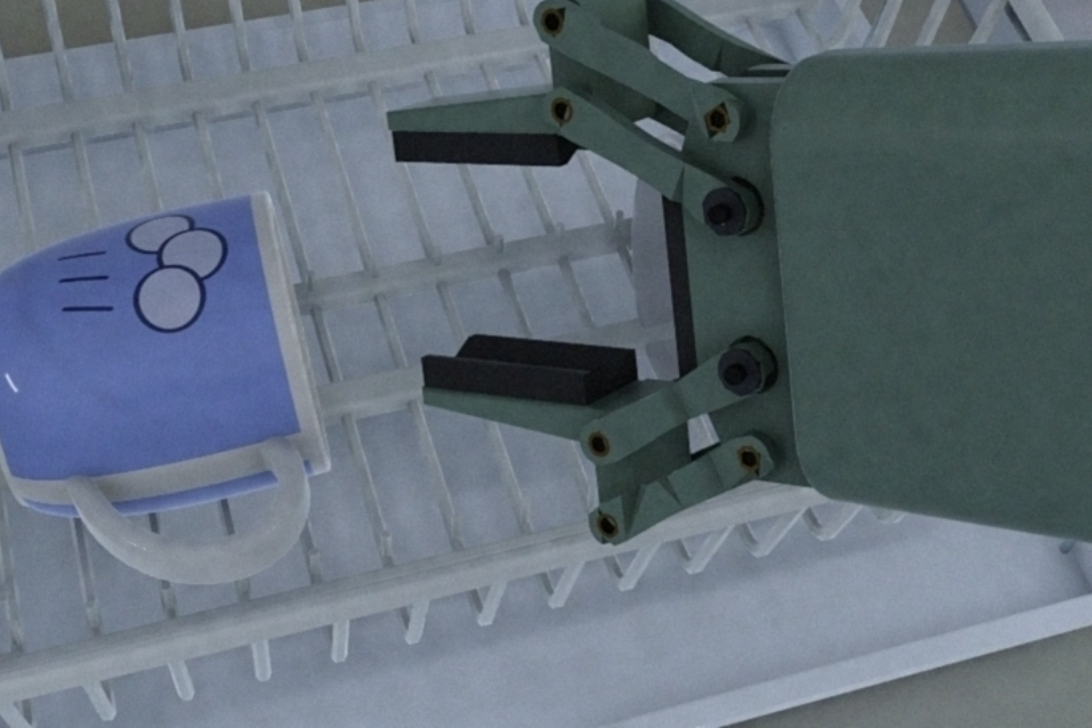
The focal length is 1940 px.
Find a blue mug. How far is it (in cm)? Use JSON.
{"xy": [207, 328], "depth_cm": 52.4}
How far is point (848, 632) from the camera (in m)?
0.626
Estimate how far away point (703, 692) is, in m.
0.607
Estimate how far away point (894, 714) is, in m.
0.611
